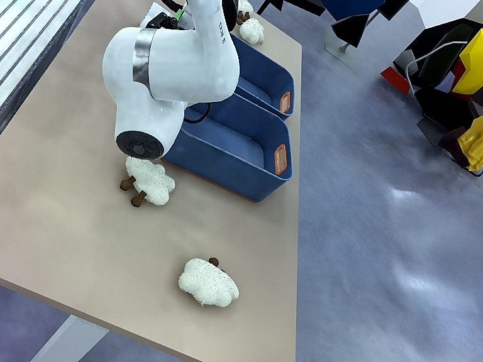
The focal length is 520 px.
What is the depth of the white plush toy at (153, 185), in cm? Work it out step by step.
Real size ≈ 8.7 cm
Edge pixels: (126, 179), (172, 190)
Size in the image = √((172 − 126)² + (190 − 179)²) = 47 px
Distance = focal length × real size ÷ size in the image = 520 × 8.7 ÷ 47 = 96.3 cm
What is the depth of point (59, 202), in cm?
81.4
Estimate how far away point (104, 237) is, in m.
0.824
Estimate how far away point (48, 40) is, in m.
1.243
